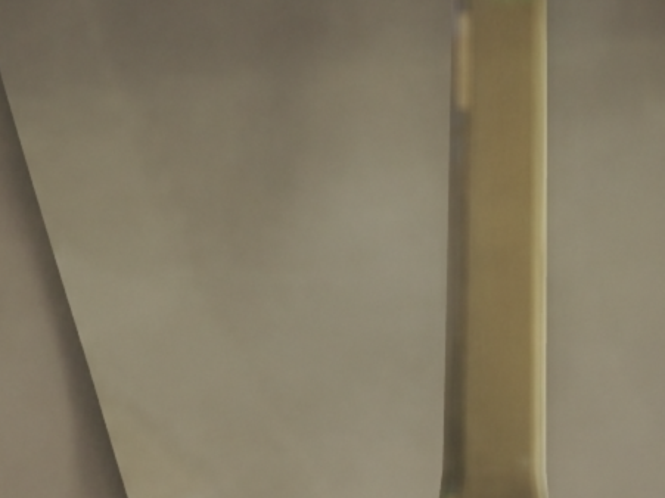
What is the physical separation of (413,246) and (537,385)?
0.097 m

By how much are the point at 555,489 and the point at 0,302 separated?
11.2 centimetres

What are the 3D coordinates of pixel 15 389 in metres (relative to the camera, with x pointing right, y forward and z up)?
(-0.060, 0.267, -0.027)

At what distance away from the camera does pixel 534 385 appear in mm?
165

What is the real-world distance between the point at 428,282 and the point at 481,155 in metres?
0.096

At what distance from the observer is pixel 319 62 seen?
24.9 centimetres

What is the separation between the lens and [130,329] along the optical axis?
0.261 m

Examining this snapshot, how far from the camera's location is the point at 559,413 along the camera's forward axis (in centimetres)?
27.1

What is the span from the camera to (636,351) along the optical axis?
26.8 cm

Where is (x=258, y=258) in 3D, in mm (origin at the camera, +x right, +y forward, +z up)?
(-13, 259, -2)

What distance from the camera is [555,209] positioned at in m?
0.259

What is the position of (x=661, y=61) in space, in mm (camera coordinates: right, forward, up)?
(58, 252, 33)

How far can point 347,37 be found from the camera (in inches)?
9.78

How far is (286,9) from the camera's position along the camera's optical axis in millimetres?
246

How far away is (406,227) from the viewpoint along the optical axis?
259 millimetres

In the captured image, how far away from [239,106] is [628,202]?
7.3 centimetres
